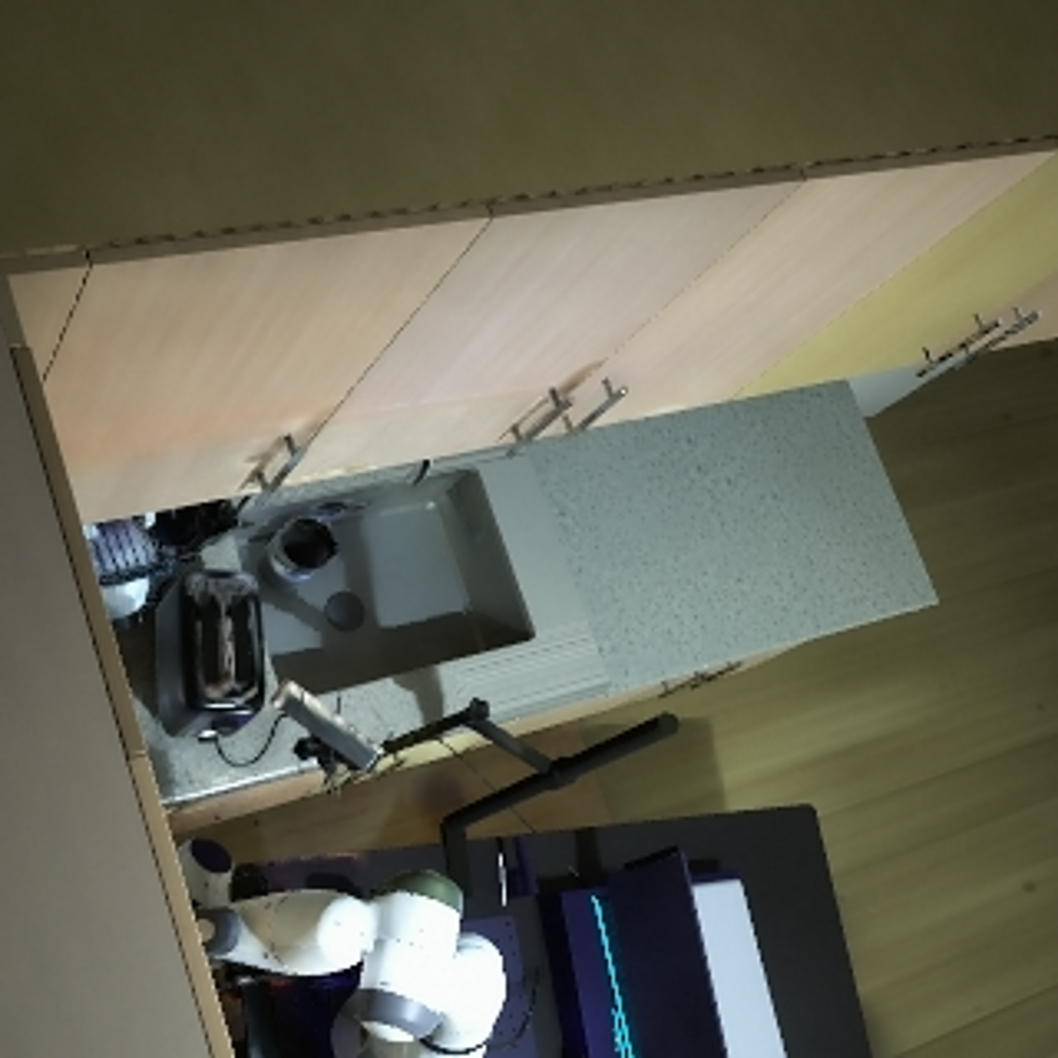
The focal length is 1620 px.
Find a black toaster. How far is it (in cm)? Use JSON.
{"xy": [223, 669], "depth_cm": 260.5}
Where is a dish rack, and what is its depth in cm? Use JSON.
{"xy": [206, 533], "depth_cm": 244.4}
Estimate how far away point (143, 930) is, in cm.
126.8
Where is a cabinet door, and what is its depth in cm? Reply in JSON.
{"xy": [500, 322], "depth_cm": 194.1}
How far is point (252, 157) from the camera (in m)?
1.550
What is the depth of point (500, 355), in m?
2.061
